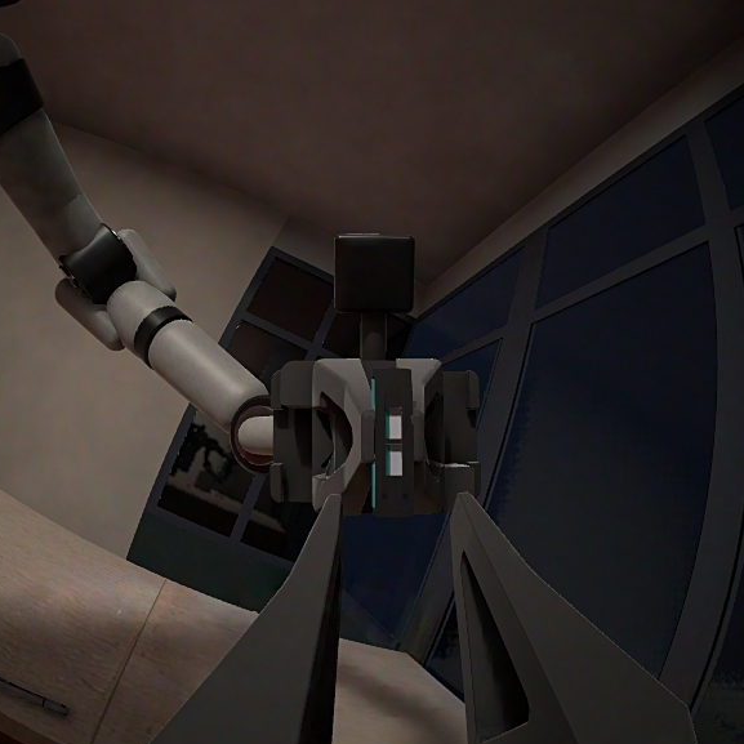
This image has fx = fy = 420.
If the hand keeps moving straight where it points, how far until the fingertips are level with the point at (208, 343)? Give it in centimeters. Roughly is fine. Digits only. 25
If the hand keeps moving straight where it points, how far until the fingertips are level with the point at (157, 334)? Give it in centimeters. Roughly is fine. Digits only. 25
If the hand keeps moving straight where it points, how far until the fingertips are level with the point at (427, 454)? Give it in centimeters. Roughly is fine. Digits only. 6
lateral delta fingertips to the point at (157, 334)
Give it in centimeters. Roughly is fine. Digits only. Positive means right. -20
Align with the point at (427, 454): left or right? right
L/R offset to the point at (208, 343) from the tips? Give it in centimeters. Roughly is fine. Digits only. Count right as positive. -15
